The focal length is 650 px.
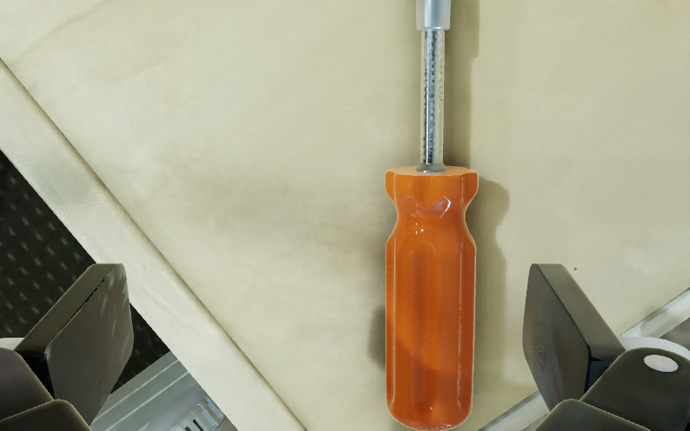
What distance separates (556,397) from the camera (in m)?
0.120

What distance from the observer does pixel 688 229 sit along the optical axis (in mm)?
230

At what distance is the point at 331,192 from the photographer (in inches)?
8.82

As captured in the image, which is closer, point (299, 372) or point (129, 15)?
point (129, 15)

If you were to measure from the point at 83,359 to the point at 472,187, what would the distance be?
4.99 inches

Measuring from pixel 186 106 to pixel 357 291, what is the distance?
0.086m

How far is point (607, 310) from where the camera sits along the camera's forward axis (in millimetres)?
235

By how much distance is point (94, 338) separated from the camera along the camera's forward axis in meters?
0.121

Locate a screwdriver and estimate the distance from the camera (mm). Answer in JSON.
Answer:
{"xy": [415, 387], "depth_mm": 210}

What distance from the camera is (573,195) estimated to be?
0.227 meters

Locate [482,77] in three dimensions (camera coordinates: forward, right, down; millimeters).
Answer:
(218, 46, -46)

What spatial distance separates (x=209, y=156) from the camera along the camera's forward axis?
221 mm

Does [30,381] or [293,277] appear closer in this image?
[30,381]

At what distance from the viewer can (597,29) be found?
0.216 meters

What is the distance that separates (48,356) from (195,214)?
123 millimetres

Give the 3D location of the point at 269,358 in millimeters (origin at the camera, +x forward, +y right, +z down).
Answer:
(235, -27, 52)

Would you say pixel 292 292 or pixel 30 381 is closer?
pixel 30 381

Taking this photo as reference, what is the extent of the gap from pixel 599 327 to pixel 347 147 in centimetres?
12.6
